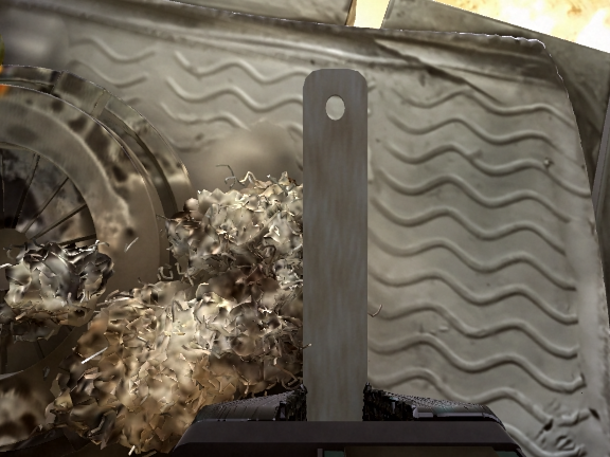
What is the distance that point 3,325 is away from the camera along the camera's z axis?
0.614ft

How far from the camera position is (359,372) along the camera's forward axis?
0.512 feet

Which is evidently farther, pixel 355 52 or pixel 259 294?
pixel 355 52

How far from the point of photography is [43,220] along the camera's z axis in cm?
22.6

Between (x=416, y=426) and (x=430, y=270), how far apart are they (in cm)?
14.7

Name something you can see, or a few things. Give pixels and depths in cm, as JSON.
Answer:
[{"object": "grey metal strip", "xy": [334, 169], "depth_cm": 15.5}]

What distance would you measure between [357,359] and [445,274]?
0.292ft

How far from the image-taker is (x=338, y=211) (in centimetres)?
15.5

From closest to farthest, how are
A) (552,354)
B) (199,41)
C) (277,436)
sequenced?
(277,436)
(552,354)
(199,41)

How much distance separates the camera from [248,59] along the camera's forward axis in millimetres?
243

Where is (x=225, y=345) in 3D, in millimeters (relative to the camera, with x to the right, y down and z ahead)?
(-31, 46, 147)

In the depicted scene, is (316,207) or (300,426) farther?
(316,207)

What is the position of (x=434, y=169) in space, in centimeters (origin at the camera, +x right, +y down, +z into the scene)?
(7.9, -3.6, 22.4)

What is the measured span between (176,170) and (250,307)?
0.359 ft

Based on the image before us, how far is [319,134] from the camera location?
0.155 m

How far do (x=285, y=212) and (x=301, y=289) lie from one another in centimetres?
3.6

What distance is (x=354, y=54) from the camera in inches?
9.37

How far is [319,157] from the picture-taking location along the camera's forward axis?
0.509ft
